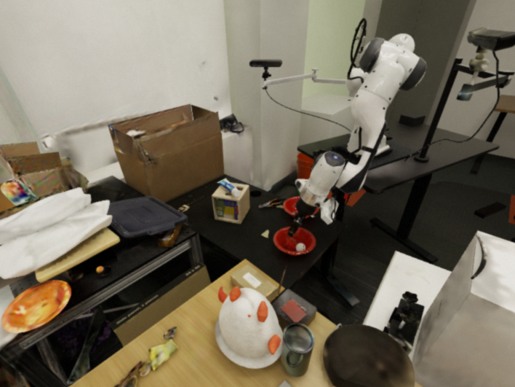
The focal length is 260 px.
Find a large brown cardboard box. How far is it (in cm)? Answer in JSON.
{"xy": [185, 145], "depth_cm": 137.6}
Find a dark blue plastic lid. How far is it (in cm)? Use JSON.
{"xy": [133, 222], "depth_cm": 103.1}
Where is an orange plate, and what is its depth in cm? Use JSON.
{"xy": [37, 303], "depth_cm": 84.2}
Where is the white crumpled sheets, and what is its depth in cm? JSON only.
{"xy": [48, 236], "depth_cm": 85.7}
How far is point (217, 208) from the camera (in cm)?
128.4
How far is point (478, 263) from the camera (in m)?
0.614
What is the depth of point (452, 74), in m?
1.111
